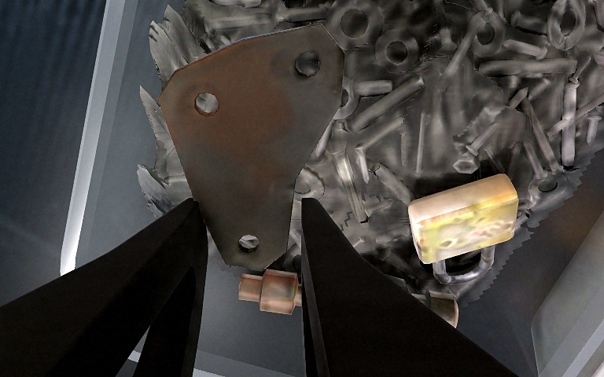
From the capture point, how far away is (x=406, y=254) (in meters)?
0.204

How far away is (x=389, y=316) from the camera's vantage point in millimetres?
60

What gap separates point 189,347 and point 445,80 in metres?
0.090

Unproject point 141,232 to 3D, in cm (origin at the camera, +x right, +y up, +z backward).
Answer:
(-2.6, -0.7, -8.9)

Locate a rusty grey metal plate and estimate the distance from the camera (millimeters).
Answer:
[255,162], 104 millimeters

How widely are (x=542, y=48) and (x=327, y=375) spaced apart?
13.6 cm

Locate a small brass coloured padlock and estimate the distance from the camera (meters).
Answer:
(464, 216), 0.161 meters

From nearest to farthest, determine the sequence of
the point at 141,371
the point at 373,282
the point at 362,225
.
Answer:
the point at 373,282, the point at 141,371, the point at 362,225

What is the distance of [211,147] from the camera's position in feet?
0.335

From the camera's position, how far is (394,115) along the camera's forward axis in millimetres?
151

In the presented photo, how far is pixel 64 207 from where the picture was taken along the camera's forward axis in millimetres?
211

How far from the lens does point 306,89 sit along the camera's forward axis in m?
0.098

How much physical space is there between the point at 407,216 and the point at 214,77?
0.346 ft

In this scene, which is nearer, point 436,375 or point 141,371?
point 436,375

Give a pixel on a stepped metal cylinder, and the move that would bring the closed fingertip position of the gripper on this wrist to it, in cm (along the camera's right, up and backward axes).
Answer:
(278, 291), offset (0.2, -2.8, -7.5)

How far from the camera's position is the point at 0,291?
8.98 inches

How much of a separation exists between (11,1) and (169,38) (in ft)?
0.219

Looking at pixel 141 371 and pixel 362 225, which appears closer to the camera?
pixel 141 371

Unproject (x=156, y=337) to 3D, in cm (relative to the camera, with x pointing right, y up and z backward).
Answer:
(-2.6, -2.7, -9.9)

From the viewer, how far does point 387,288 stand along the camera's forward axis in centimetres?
6.7
